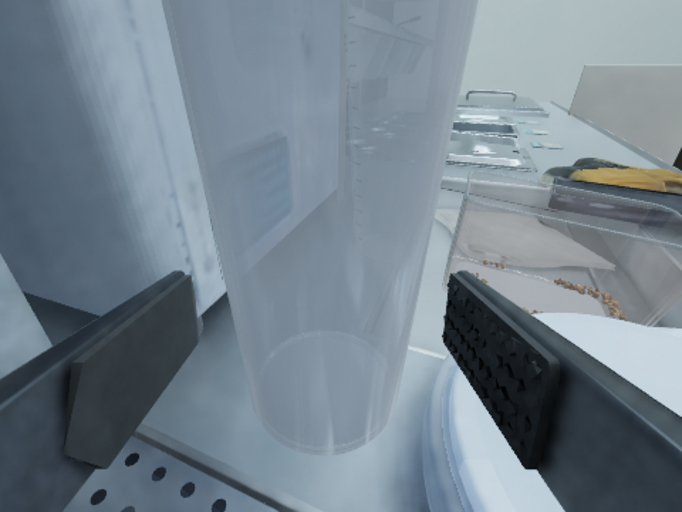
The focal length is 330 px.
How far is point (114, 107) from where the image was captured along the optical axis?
11.0 centimetres

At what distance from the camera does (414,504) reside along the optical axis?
0.123 m

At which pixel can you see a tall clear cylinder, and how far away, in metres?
(297, 137), 0.069 metres

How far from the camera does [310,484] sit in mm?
127

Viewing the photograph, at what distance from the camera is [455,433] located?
11.2 cm

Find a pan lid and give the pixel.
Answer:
(476, 150)

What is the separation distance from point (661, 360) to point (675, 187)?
0.410 metres

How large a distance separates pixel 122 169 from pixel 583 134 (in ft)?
3.165

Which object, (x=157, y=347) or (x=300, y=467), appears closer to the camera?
(x=157, y=347)

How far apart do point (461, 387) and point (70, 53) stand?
17.4 centimetres

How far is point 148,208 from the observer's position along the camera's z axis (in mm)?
129

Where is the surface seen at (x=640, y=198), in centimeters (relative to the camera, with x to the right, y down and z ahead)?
(32.2, -6.2, 37.0)

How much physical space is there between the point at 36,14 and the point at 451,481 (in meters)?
0.191

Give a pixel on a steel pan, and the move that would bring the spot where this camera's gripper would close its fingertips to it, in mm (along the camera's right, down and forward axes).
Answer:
(506, 130), offset (445, -353, 789)

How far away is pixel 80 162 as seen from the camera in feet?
0.392

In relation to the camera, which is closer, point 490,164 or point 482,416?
point 482,416

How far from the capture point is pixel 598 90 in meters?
1.032

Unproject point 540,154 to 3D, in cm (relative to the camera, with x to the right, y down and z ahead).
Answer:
(36.0, -18.5, 61.3)

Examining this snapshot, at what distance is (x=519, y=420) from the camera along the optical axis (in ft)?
0.220

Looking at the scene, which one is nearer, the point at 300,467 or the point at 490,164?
the point at 300,467
